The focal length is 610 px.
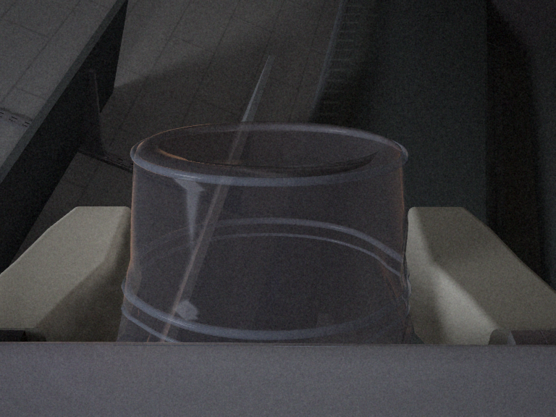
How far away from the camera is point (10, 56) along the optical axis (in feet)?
5.060

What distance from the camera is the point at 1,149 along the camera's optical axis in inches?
54.38

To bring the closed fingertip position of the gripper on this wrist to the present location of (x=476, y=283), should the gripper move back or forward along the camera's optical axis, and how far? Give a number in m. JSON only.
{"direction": "back", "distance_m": 0.027}

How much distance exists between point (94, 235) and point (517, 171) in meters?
1.984

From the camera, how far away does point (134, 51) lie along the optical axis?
1.697 metres

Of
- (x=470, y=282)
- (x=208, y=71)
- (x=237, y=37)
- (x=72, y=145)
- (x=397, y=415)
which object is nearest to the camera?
(x=397, y=415)

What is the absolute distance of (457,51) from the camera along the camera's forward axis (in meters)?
1.935

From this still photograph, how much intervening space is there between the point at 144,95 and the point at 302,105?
46.5 centimetres

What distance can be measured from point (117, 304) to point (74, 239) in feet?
0.058

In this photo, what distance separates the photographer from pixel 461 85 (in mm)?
1832

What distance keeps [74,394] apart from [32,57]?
163.9cm

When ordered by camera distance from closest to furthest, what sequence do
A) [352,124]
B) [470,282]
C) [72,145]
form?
[470,282]
[72,145]
[352,124]

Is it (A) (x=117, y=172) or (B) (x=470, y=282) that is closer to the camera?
(B) (x=470, y=282)

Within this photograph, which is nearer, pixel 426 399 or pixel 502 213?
pixel 426 399

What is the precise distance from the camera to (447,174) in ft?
5.191

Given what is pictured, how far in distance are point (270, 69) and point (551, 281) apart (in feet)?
3.150

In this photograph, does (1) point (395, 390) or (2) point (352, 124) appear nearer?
(1) point (395, 390)

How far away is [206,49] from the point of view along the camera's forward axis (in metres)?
1.800

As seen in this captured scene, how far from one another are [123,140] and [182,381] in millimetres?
1473

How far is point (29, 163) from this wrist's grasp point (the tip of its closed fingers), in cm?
104.7

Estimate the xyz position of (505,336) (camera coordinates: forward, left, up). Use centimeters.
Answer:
(11.8, -4.4, -2.5)

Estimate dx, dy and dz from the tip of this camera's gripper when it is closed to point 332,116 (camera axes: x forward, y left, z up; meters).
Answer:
(1.464, -0.147, 0.254)

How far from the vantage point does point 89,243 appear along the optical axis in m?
0.139

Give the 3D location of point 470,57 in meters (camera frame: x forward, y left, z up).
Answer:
(1.938, -0.611, 0.478)

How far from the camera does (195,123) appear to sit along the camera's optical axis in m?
1.621

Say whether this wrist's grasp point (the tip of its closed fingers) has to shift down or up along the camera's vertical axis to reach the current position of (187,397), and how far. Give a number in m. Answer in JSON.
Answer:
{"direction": "down", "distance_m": 0.018}

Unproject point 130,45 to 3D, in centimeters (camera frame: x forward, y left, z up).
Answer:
(170.4, 41.0, 45.2)
